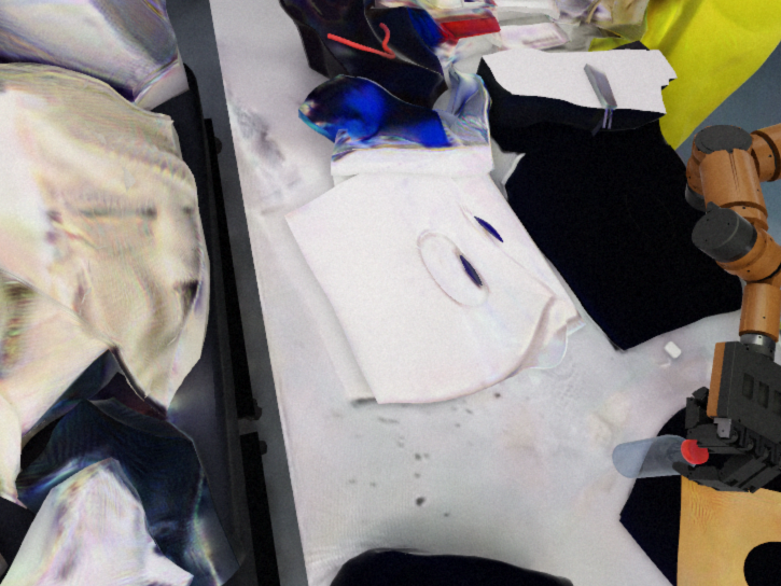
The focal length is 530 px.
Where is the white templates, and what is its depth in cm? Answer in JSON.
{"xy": [458, 329], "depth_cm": 116.0}
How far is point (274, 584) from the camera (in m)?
1.435
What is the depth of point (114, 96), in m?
1.384
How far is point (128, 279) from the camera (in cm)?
114.6
